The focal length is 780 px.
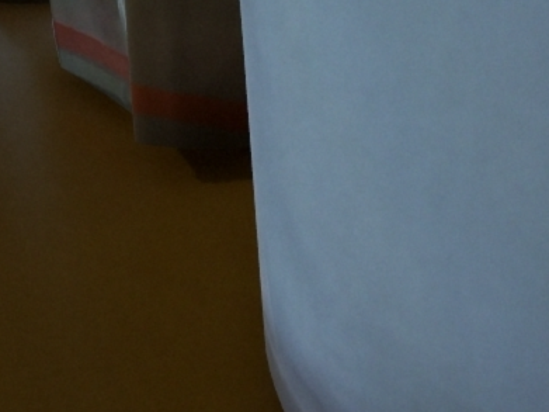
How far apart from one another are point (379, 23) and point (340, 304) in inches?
1.51

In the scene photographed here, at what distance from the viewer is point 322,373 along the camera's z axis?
0.11 metres

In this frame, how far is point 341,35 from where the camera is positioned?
0.08 meters

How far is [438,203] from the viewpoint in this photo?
0.08m

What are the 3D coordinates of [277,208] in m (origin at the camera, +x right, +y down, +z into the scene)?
(0.000, 0.000, 0.110)

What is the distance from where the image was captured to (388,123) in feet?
0.26

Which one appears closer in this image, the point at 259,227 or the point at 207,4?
the point at 259,227

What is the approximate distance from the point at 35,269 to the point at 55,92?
0.11 m

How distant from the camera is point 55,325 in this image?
0.16 metres

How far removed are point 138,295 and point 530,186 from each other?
0.376 ft

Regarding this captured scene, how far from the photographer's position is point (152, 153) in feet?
0.75

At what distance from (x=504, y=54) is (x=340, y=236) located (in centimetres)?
3.5

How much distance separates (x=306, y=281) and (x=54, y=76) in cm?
20.1

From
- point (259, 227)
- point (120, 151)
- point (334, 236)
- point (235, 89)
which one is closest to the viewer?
point (334, 236)

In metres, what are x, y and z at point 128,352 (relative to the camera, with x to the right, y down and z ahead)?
(-0.028, 0.028, 0.152)

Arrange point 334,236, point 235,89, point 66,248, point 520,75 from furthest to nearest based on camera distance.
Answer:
point 235,89 > point 66,248 > point 334,236 > point 520,75

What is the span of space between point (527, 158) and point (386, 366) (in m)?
0.04

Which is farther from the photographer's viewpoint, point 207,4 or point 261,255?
point 207,4

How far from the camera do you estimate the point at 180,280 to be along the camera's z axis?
17.3 cm

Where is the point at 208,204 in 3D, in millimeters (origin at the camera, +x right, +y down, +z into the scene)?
(-17, 0, 203)

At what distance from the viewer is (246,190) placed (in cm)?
21.0

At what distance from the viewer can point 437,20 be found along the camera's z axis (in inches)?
2.67

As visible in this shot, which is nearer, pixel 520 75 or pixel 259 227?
pixel 520 75
